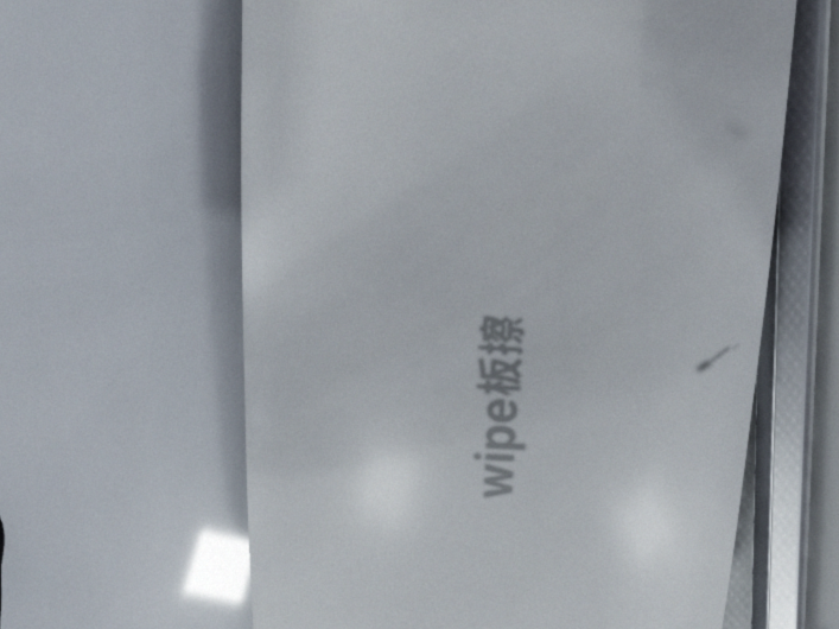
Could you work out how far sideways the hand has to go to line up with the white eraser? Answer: left 0.4 inches
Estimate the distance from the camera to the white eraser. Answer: approx. 5.0 inches
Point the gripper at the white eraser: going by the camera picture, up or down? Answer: up
